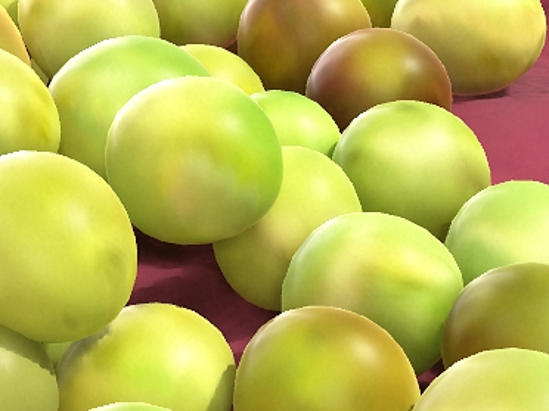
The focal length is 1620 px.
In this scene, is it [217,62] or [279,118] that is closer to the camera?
[279,118]

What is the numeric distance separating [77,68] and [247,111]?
4.5 cm

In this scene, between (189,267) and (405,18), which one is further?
(405,18)

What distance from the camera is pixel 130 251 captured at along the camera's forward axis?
0.27m

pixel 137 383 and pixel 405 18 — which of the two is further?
pixel 405 18

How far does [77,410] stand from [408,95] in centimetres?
12.7

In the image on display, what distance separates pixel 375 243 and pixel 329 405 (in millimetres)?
39

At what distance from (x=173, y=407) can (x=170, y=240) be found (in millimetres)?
48

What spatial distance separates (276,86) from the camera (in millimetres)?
389

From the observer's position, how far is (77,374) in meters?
0.27

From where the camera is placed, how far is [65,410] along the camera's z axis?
0.27 metres

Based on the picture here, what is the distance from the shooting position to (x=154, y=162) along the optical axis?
11.56 inches

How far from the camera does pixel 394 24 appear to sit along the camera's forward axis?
1.335ft

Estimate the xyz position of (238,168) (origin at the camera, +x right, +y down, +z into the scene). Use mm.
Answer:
(-7, -7, 295)

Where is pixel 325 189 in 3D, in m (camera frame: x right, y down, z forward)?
(0.010, -0.003, 0.319)

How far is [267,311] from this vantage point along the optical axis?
0.33 metres

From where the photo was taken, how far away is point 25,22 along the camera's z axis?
35.8 centimetres
